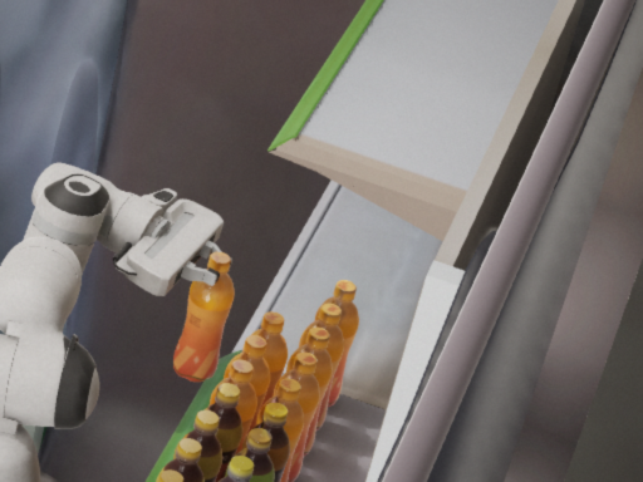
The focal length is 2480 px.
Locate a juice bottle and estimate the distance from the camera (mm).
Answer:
(209, 309), 3555 mm

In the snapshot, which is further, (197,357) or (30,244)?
(197,357)

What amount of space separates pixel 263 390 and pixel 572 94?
3.544 feet

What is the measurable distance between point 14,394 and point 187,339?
512mm

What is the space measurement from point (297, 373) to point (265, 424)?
135 mm

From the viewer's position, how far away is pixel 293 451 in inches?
134.04

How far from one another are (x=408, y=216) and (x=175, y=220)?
34.1cm

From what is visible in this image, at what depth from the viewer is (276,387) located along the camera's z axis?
3.442 meters

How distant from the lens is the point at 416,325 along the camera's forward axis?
8.239 ft

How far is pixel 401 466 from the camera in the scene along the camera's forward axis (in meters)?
1.929

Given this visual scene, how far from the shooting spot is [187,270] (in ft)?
11.566

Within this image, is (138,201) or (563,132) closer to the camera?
(563,132)

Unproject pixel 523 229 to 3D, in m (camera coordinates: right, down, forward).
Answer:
(0.183, -0.011, 2.255)

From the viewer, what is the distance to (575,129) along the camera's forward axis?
244.0 centimetres

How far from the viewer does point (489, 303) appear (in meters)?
2.142

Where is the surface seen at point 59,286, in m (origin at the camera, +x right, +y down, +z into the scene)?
(-0.337, 0.059, 3.191)

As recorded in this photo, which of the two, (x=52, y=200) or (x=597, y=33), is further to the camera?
(x=52, y=200)

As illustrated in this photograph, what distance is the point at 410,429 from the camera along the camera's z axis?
1.977m
